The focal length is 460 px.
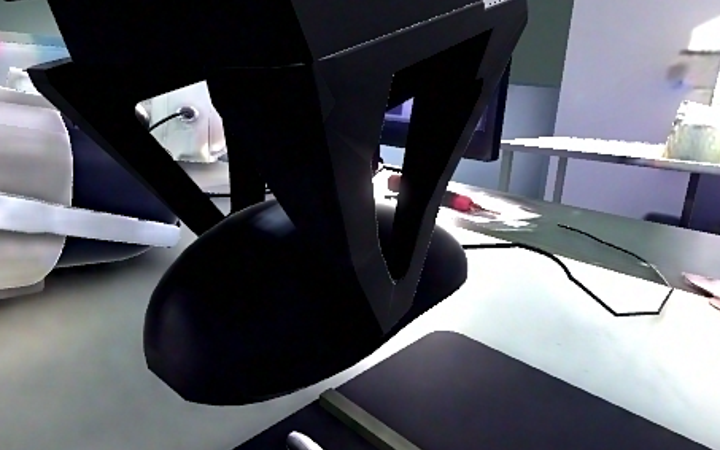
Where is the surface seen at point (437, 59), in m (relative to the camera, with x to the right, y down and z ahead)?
(0.015, -0.031, 0.085)

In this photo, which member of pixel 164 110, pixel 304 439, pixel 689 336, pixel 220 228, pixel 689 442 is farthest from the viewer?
pixel 164 110

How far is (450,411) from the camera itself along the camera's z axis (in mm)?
207

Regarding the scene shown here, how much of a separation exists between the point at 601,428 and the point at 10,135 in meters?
0.324

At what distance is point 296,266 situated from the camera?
107 millimetres

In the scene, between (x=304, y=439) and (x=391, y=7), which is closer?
(x=391, y=7)

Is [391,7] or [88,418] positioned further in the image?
[88,418]

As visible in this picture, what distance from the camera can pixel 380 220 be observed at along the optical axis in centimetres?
13.2

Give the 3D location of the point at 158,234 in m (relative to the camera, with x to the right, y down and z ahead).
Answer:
(-0.141, 0.006, 0.314)

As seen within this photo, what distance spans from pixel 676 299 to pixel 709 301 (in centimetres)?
2.0

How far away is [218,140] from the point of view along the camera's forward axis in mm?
713

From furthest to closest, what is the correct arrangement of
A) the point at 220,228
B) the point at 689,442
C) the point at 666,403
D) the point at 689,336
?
the point at 689,336
the point at 666,403
the point at 689,442
the point at 220,228

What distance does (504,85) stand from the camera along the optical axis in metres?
0.503

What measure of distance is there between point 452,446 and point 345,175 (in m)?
0.158

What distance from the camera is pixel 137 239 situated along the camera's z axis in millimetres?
301

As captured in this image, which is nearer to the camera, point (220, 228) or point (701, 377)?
point (220, 228)

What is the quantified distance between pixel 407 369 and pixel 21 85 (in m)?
0.663

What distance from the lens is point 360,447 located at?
183 mm

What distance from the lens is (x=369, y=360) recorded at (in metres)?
0.245

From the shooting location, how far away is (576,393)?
226 mm

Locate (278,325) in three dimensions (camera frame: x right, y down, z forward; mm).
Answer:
(-18, 22, 100)

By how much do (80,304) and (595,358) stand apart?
304mm

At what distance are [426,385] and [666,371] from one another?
135mm
